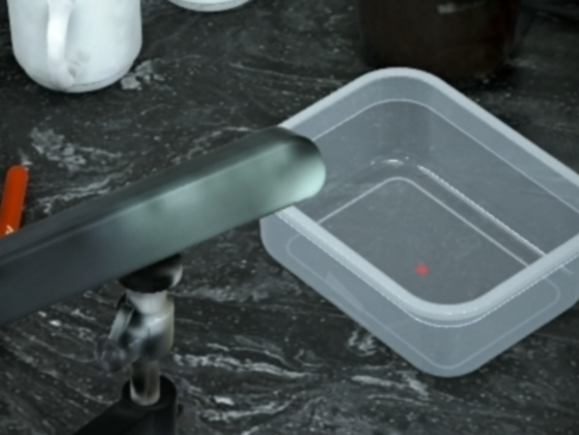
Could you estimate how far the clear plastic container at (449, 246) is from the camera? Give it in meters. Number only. 1.94
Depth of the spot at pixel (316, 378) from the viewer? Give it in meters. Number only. 1.87
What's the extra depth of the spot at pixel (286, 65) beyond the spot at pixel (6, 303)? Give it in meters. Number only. 0.56
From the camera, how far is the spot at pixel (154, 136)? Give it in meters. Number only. 2.02
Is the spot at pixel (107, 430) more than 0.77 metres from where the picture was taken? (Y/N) Y
